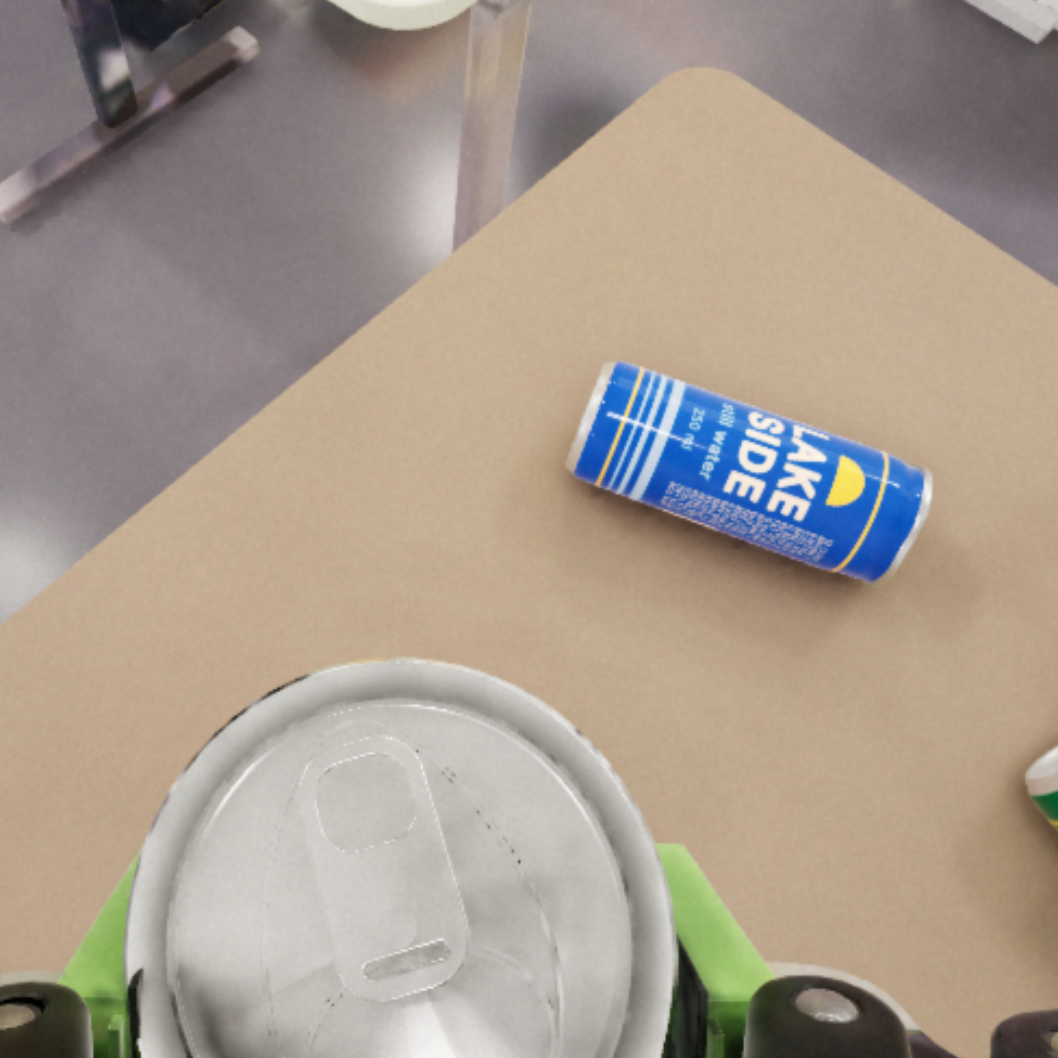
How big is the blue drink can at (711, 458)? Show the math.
Physical size ≈ 13.3 cm
Edges: (585, 413), (916, 533)
Apparent size = √((916 − 585)² + (533 − 413)²) = 352 px
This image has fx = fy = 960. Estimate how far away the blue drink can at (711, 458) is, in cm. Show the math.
Distance from the camera = focal length × physical size / apparent size = 960 × 13.3 / 352 = 36.3 cm
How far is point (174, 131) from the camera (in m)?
1.67
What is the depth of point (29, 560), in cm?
136.2
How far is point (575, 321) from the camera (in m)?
0.46
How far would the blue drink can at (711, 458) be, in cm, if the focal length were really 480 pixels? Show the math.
Distance from the camera = focal length × physical size / apparent size = 480 × 13.3 / 352 = 18.1 cm
